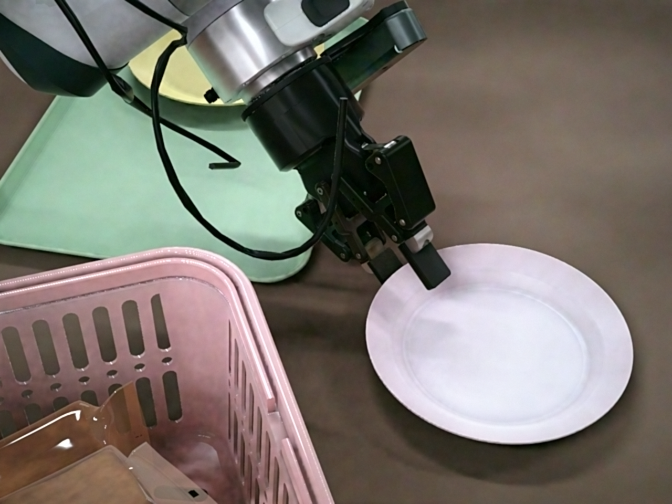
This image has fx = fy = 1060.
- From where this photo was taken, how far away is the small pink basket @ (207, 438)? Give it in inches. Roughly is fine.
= 27
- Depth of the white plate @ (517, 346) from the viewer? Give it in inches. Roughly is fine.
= 30
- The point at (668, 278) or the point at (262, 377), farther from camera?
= point at (668, 278)
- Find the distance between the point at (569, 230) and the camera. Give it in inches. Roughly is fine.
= 33
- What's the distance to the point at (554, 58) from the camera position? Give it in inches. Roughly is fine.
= 40
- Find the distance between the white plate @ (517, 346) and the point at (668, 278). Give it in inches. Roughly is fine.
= 6
